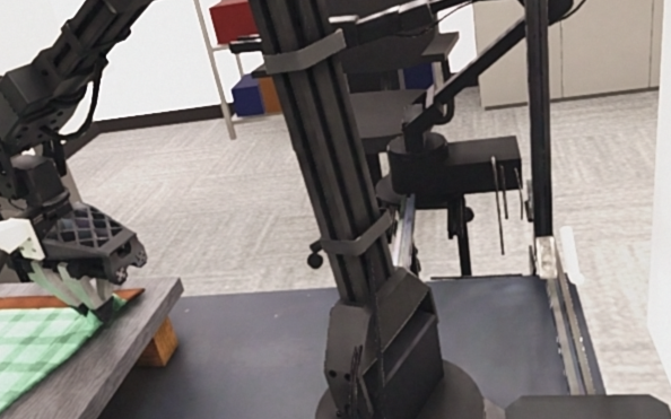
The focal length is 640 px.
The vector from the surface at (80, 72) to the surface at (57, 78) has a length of 18 mm.
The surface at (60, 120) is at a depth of 537 mm.
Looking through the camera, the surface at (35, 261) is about 615 mm away.
